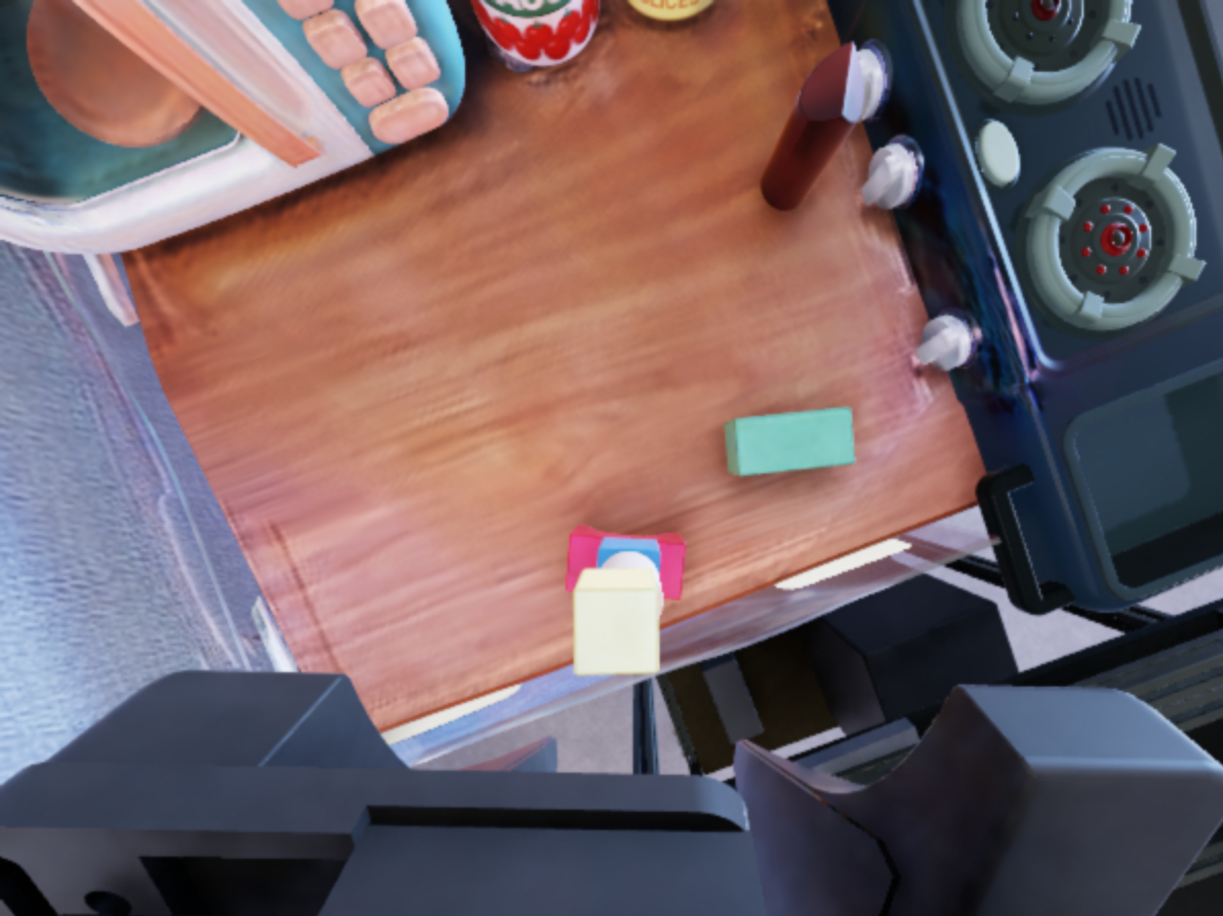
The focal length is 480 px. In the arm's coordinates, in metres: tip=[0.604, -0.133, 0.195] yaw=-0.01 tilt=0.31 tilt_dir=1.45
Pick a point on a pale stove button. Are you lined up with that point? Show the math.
Pale stove button: at (992, 154)
Spot straight below the gripper: (640, 607)
Error right in the image: about 0.162 m
Error up in the image: about 0.238 m
Image right, in the arm's axes = (cos(yaw), sin(yaw)) = (cos(-0.01), sin(-0.01)) = (1.000, -0.010)
Image up, in the arm's axes = (-sin(yaw), cos(yaw)) = (0.010, 1.000)
Move = error right * image right + error up * image up = 0.162 * (1.000, -0.010) + 0.238 * (0.010, 1.000) = (0.164, 0.236) m
Goal = tip + move = (0.604, -0.133) + (0.164, 0.236) = (0.768, 0.103) m
Distance to move = sqrt(0.164^2 + 0.236^2) = 0.287 m
Lined up (within 0.02 m)? 0.287 >= 0.02, so no
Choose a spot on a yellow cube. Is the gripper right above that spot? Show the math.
Yellow cube: at (601, 646)
Spot straight below the gripper: (640, 607)
Error right in the image: about -0.015 m
Error up in the image: about 0.025 m (measured in the arm's xy plane; from this camera angle, the point appears below the landing spot)
Image right, in the arm's axes = (cos(yaw), sin(yaw)) = (cos(-0.01), sin(-0.01)) = (1.000, -0.010)
Image up, in the arm's axes = (-sin(yaw), cos(yaw)) = (0.010, 1.000)
Move = error right * image right + error up * image up = -0.015 * (1.000, -0.010) + 0.025 * (0.010, 1.000) = (-0.015, 0.025) m
Goal = tip + move = (0.604, -0.133) + (-0.015, 0.025) = (0.589, -0.108) m
Distance to move = sqrt((-0.015)^2 + 0.025^2) = 0.029 m
Lined up (within 0.02 m)? 0.029 >= 0.02, so no
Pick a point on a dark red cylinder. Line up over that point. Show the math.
Dark red cylinder: at (812, 113)
Spot straight below the gripper: (640, 607)
Error right in the image: about 0.065 m
Error up in the image: about 0.235 m
Image right, in the arm's axes = (cos(yaw), sin(yaw)) = (cos(-0.01), sin(-0.01)) = (1.000, -0.010)
Image up, in the arm's axes = (-sin(yaw), cos(yaw)) = (0.010, 1.000)
Move = error right * image right + error up * image up = 0.065 * (1.000, -0.010) + 0.235 * (0.010, 1.000) = (0.067, 0.234) m
Goal = tip + move = (0.604, -0.133) + (0.067, 0.234) = (0.671, 0.101) m
Distance to move = sqrt(0.067^2 + 0.234^2) = 0.243 m
Lined up already (within 0.02 m)? 0.243 >= 0.02, so no
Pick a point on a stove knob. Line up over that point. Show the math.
Stove knob: at (879, 183)
Spot straight below the gripper: (640, 607)
Error right in the image: about 0.119 m
Error up in the image: about 0.235 m
Image right, in the arm's axes = (cos(yaw), sin(yaw)) = (cos(-0.01), sin(-0.01)) = (1.000, -0.010)
Image up, in the arm's axes = (-sin(yaw), cos(yaw)) = (0.010, 1.000)
Move = error right * image right + error up * image up = 0.119 * (1.000, -0.010) + 0.235 * (0.010, 1.000) = (0.121, 0.234) m
Goal = tip + move = (0.604, -0.133) + (0.121, 0.234) = (0.725, 0.101) m
Distance to move = sqrt(0.121^2 + 0.234^2) = 0.263 m
Lined up already (within 0.02 m)? 0.263 >= 0.02, so no
